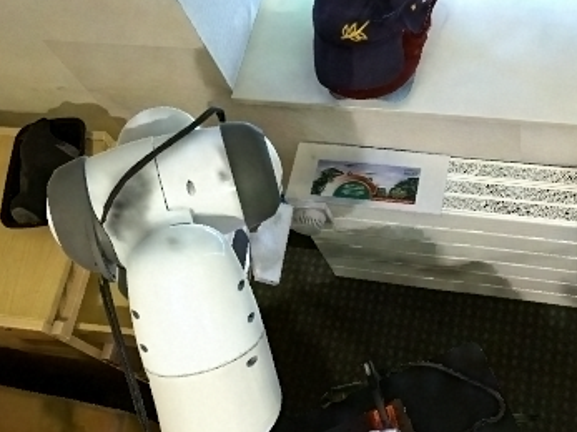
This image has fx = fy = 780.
From where this photo was taken, how far away is the dark blue cap at (346, 9) in feet?
=> 4.2
From where this photo was taken, how far away is the dark red cap at (416, 45) in feet?
=> 4.3
From where this photo was taken, how far away is pixel (223, 105) in feet?
=> 4.9
From where this photo was taken, how far away is pixel (197, 226) in feet?
=> 2.2
From where this photo was taken, how far away is pixel (47, 4) in feet?
=> 4.3
From where this photo was taken, how far away is pixel (511, 294) in feet?
=> 5.7
What's the distance to pixel (83, 421) from the camera position in feet?
=> 4.4
Relative to the camera, is pixel (298, 186) nearer than pixel (424, 5)? Reply YES or NO.
=> NO.
